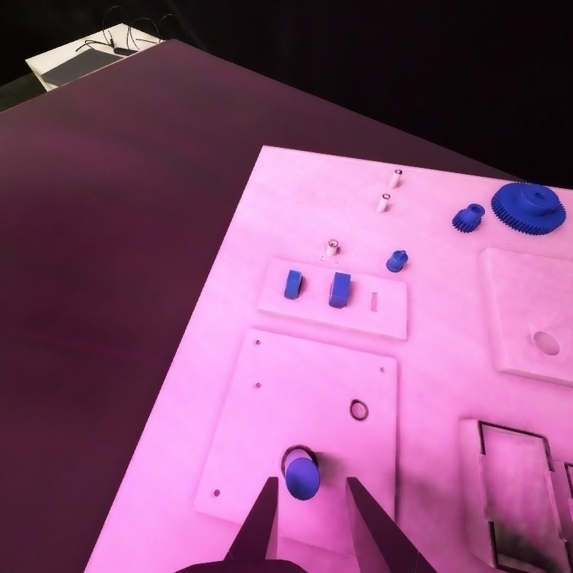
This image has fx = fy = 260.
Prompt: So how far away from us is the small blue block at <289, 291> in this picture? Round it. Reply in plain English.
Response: Depth: 20 centimeters.

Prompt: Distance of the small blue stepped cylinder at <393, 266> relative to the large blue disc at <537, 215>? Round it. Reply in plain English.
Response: 16 centimeters or so.

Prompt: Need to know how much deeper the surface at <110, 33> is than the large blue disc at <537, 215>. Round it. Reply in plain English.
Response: Just about 71 centimeters.

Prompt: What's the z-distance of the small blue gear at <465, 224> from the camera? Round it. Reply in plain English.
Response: Looks like 24 centimeters.

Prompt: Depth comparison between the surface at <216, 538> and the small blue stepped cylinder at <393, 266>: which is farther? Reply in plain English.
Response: Looks like the small blue stepped cylinder at <393, 266>.

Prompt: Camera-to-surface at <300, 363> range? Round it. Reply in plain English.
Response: It's 18 centimeters away.

